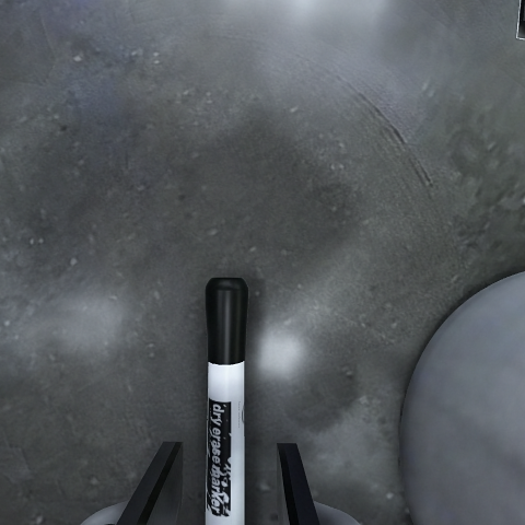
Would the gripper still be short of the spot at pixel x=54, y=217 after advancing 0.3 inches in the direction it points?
yes
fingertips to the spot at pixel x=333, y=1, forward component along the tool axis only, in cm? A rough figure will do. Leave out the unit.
2
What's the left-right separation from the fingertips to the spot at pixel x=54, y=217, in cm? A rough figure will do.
9 left
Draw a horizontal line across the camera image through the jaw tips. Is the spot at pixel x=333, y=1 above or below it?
above
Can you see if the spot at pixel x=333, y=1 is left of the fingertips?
no
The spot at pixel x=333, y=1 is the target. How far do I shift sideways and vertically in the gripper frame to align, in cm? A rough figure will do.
5 right; 22 up
